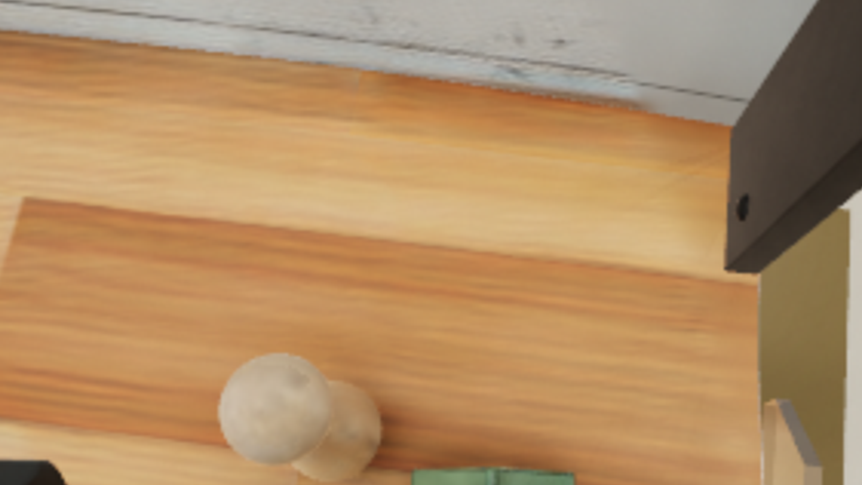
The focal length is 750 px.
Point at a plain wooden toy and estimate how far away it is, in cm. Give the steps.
Pixel: (296, 406)
Edge pixels: (288, 463), (315, 365)
Span in pixels = √((315 - 288)² + (463 - 365)²) = 102 px
Physical span ≈ 1.8 cm
Depth = focal length · physical span / span in pixels = 750 · 1.8 / 102 = 13.2 cm
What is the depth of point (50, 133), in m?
0.209
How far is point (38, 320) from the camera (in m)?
0.196
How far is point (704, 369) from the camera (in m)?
0.191
